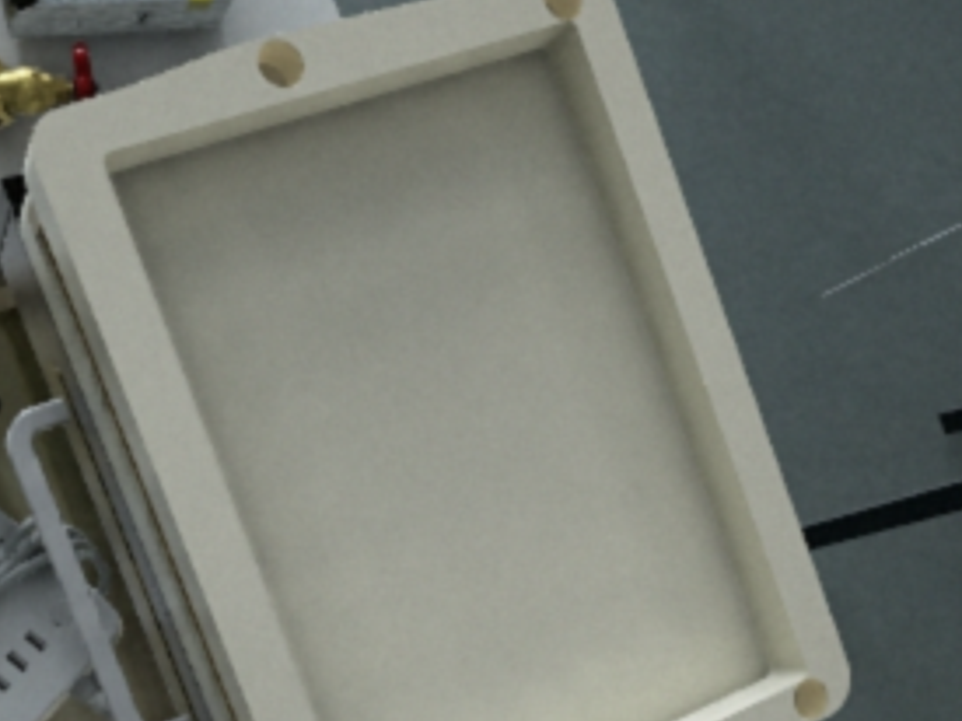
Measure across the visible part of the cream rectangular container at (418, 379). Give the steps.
True size ≈ 27.9 cm
Edge pixels: (147, 553), (734, 343)
Size in pixels = √((734 − 147)² + (553 − 343)²) = 623 px
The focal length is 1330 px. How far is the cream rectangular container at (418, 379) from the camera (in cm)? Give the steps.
Depth = focal length × true size ÷ size in pixels = 1330 × 27.9 ÷ 623 = 59.6 cm
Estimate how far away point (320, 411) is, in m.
0.56
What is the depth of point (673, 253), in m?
0.60
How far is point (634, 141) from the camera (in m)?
0.59
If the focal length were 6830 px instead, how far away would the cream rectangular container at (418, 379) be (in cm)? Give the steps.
Depth = focal length × true size ÷ size in pixels = 6830 × 27.9 ÷ 623 = 305.9 cm
